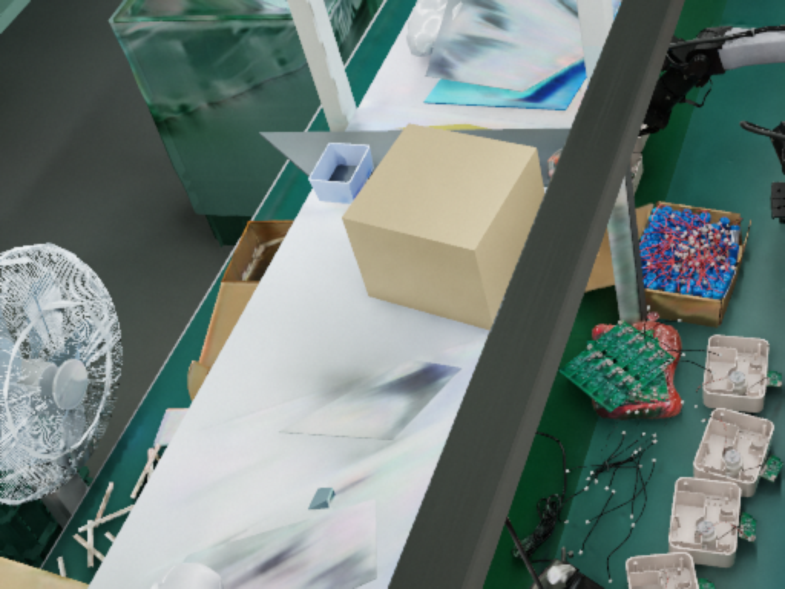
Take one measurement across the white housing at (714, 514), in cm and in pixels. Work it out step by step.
True size ≈ 13.2 cm
Edges: (708, 565), (718, 481)
Size in pixels = √((718 - 708)² + (565 - 481)²) = 85 px
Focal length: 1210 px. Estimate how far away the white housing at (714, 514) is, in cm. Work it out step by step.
Distance = focal length × true size / size in pixels = 1210 × 13.2 / 85 = 187.9 cm
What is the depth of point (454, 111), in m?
1.908
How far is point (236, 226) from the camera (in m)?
3.589
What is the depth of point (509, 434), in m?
0.732
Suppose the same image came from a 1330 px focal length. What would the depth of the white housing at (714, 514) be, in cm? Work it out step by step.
Distance = focal length × true size / size in pixels = 1330 × 13.2 / 85 = 206.5 cm
